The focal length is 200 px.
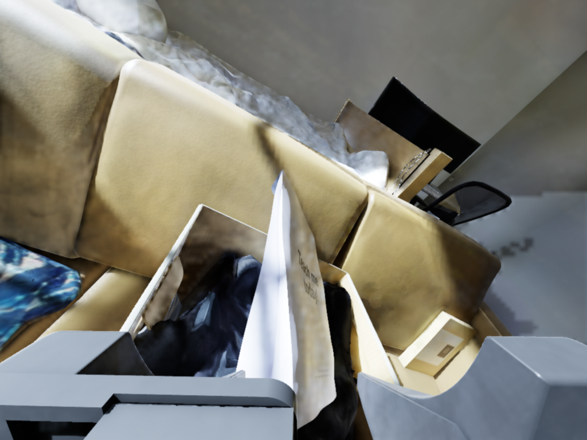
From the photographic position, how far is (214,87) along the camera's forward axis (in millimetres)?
878

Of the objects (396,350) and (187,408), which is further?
(396,350)

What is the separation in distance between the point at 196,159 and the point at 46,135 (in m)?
0.248

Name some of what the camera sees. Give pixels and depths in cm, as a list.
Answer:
- small box (433,343): 65.2 cm
- paper bag (290,278): 23.0 cm

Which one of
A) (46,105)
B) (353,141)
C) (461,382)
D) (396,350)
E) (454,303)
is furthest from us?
(353,141)

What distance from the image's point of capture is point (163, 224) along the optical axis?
16.85 inches

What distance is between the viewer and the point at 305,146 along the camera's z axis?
1.693ft

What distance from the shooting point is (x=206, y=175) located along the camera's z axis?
0.414 meters

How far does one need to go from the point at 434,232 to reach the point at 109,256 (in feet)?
2.701

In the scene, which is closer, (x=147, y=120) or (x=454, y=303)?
(x=147, y=120)

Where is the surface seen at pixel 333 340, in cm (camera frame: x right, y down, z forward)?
(8.0, 24.0, 39.7)

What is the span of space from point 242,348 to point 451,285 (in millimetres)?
700

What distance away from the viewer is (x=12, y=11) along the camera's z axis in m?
0.310

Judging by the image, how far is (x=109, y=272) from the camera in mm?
459

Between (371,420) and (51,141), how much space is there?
0.592 meters

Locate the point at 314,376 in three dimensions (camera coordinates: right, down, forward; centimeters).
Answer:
(2.4, 17.7, 22.5)

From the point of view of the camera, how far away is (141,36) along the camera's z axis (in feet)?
2.781

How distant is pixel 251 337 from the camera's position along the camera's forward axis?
19.6 cm
